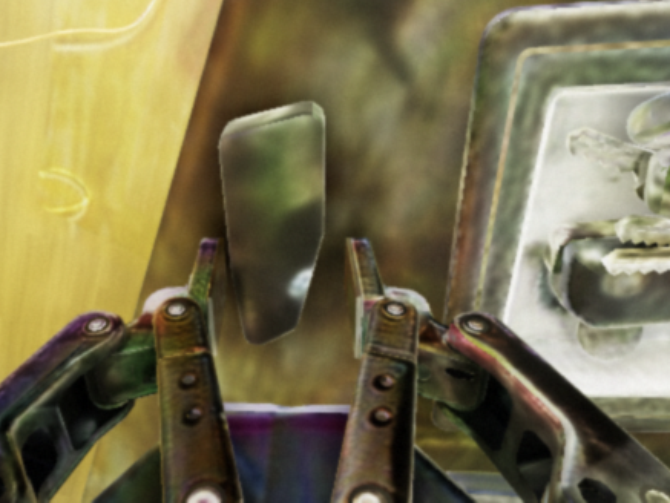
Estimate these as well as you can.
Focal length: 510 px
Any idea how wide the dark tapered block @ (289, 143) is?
approximately 2.9 centimeters
